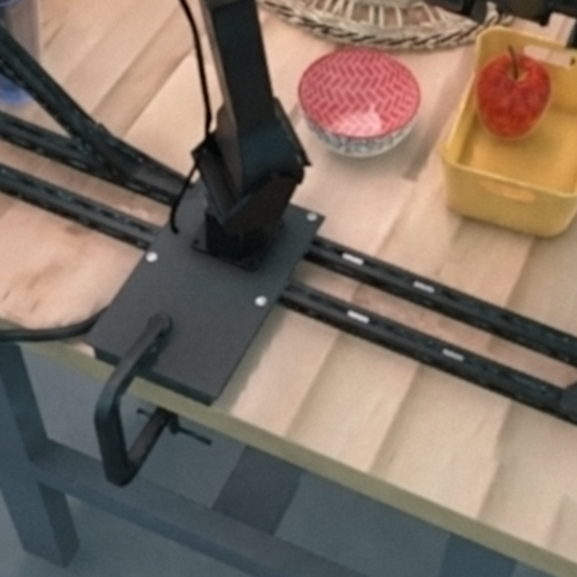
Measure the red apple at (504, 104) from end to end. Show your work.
Physical size ≈ 8.5 cm
Edge pixels: (490, 133), (531, 56)
Apparent size = sqrt((531 - 490)^2 + (133 - 56)^2) = 87 px
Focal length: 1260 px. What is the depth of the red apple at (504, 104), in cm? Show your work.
Distance from the camera = focal length * physical size / apparent size = 1260 * 8.5 / 87 = 123.1 cm
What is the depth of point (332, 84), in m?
1.265
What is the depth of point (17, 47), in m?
1.118
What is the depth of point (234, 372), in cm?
105.5
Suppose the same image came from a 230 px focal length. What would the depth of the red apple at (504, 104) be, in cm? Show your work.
Distance from the camera = focal length * physical size / apparent size = 230 * 8.5 / 87 = 22.5 cm
